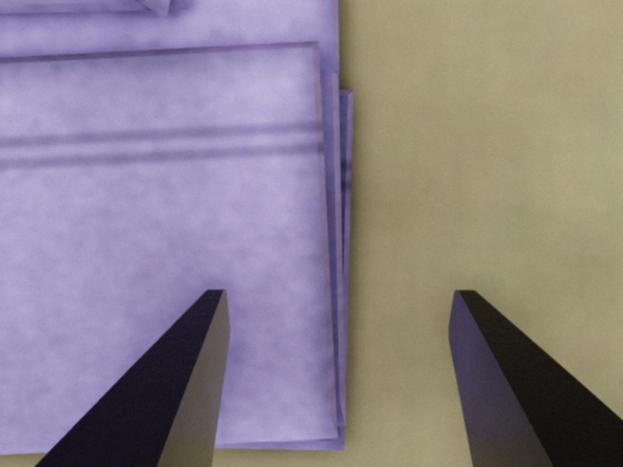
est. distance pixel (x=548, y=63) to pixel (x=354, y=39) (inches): 1.6
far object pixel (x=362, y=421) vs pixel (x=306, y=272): pixel (x=362, y=421)
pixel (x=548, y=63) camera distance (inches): 5.9
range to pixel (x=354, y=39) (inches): 5.8
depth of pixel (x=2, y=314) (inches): 5.5
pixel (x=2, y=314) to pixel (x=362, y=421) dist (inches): 3.0
